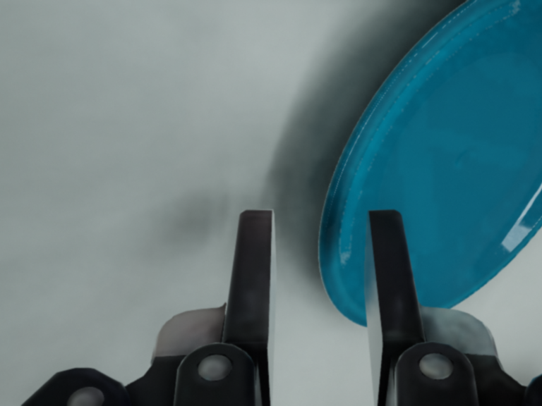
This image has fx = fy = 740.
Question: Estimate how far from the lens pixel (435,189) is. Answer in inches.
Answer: 7.3 inches

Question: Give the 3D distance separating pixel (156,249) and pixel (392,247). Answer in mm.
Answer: 52 millimeters

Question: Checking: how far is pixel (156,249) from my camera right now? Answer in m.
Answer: 0.158 meters

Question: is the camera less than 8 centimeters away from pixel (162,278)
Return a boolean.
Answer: false

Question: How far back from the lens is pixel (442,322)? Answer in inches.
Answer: 4.8 inches

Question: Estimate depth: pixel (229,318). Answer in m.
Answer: 0.123 meters

